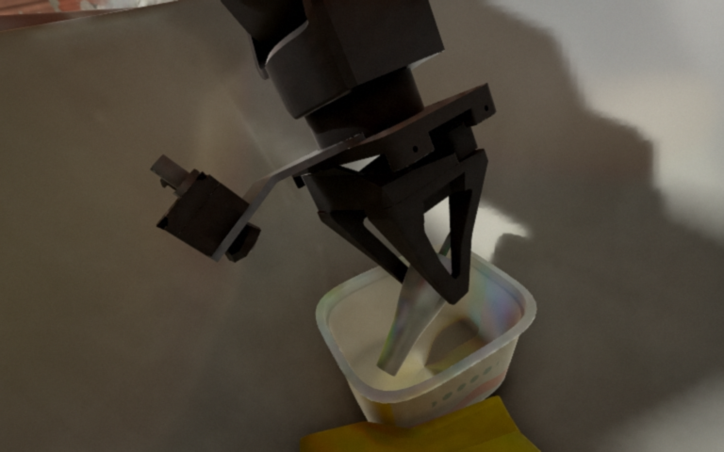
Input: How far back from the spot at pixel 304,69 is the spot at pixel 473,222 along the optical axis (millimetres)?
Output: 43mm
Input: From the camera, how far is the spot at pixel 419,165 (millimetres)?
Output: 164mm
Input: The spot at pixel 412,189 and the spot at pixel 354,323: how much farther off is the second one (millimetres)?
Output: 90mm
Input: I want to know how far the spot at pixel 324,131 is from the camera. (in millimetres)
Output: 156mm
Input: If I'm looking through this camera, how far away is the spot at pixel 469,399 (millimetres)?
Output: 196mm
